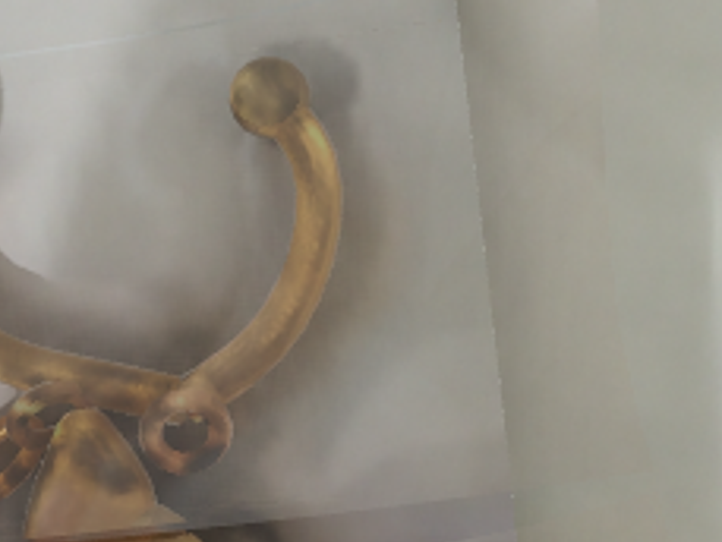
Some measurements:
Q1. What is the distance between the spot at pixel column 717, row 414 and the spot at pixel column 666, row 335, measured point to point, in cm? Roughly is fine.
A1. I'd say 1 centimetre.

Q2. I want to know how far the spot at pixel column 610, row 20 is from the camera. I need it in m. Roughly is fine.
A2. The spot at pixel column 610, row 20 sits about 0.14 metres away.

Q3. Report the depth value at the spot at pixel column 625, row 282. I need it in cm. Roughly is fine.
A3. The camera is 15 centimetres from the spot at pixel column 625, row 282.

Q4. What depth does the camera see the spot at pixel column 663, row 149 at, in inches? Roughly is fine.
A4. Its depth is about 6 inches.

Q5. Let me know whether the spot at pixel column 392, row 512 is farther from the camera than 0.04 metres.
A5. yes

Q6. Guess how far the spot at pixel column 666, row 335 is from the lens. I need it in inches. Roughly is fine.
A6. Estimated at 6 inches.

